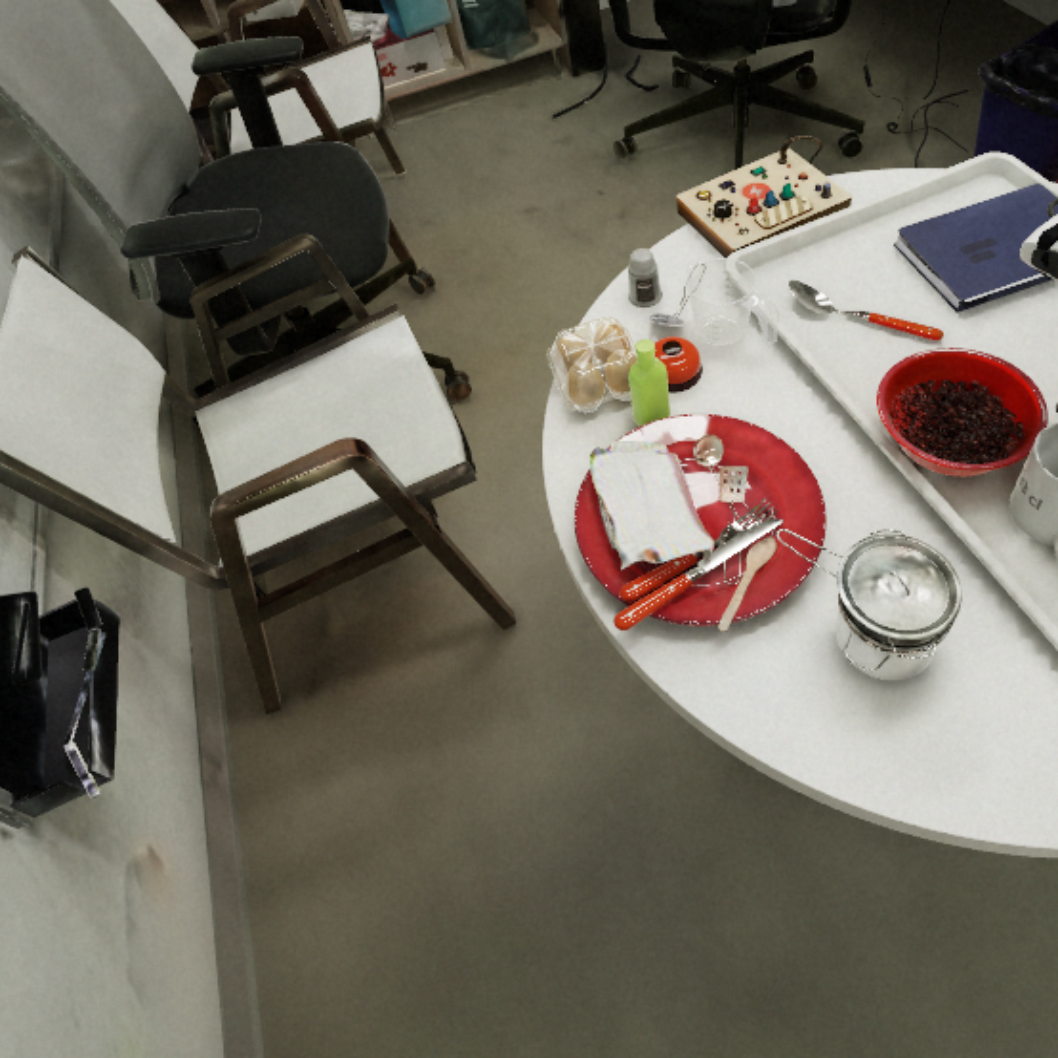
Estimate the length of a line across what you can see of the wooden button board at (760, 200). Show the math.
Actual size ≈ 20.2 cm
Edges: (693, 228), (824, 175)
Size in the image = sqrt((824 - 693)^2 + (228 - 175)^2) = 141 px
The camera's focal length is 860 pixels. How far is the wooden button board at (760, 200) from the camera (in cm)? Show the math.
Depth = focal length * actual size / size in the image = 860 * 20.2 / 141 = 123.2 cm
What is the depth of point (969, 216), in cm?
110.9
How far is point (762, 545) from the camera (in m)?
0.87
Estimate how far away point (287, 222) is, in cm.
179.5
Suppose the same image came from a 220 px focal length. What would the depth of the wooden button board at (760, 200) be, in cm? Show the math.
Depth = focal length * actual size / size in the image = 220 * 20.2 / 141 = 31.5 cm
